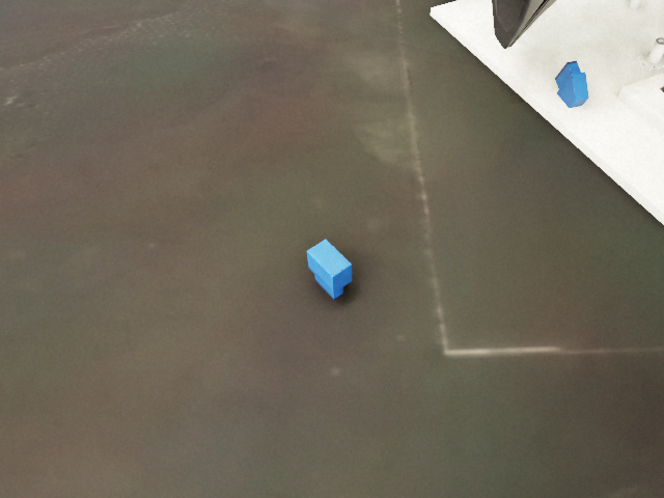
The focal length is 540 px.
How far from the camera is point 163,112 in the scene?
38.5cm

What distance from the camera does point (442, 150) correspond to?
0.350 metres

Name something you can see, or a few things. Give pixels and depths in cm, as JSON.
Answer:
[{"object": "small blue block", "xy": [572, 85], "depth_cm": 35.2}]

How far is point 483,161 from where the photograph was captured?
34.3cm

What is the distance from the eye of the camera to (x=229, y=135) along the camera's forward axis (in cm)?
36.7

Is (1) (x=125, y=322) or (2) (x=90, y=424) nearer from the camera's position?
(2) (x=90, y=424)

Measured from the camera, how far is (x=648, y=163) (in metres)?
0.327

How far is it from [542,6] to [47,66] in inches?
14.34

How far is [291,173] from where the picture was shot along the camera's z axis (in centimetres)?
34.2

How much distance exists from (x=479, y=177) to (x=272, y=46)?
208mm

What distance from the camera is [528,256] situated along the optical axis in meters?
0.296

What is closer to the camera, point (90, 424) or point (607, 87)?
point (90, 424)

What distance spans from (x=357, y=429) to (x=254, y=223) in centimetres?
13.5

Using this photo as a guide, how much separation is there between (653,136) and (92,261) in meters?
0.349

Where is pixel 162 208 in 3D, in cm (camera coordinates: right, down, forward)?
(-10.3, -2.5, 32.8)

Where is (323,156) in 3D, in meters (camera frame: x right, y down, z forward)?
(-0.006, -0.060, 0.351)

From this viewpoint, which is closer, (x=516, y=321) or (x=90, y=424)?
(x=90, y=424)

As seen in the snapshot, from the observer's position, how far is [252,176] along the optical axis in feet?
1.121
